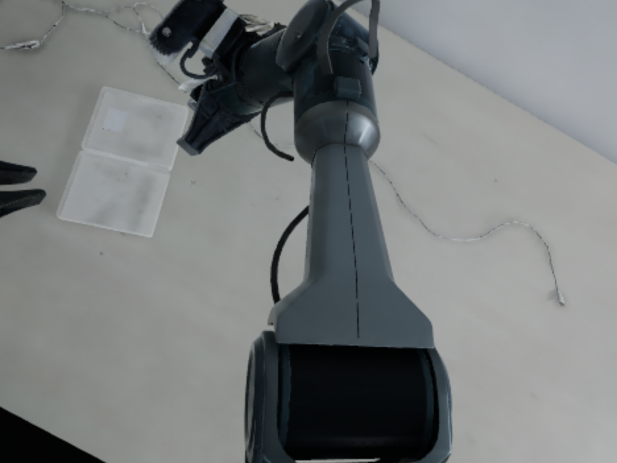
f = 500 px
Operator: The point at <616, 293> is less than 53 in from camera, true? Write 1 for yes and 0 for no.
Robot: 1
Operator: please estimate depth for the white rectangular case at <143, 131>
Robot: About 25.9 in from the camera.
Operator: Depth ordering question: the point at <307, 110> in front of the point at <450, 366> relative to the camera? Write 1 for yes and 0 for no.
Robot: 1
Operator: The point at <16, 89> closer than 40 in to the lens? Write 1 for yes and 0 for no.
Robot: 1
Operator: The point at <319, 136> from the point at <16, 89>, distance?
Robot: About 20.2 in apart.
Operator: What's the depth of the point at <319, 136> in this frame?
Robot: 12.2 in from the camera.
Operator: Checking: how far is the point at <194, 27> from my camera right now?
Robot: Around 16.7 in.
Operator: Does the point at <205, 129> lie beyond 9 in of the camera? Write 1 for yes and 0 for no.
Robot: 1
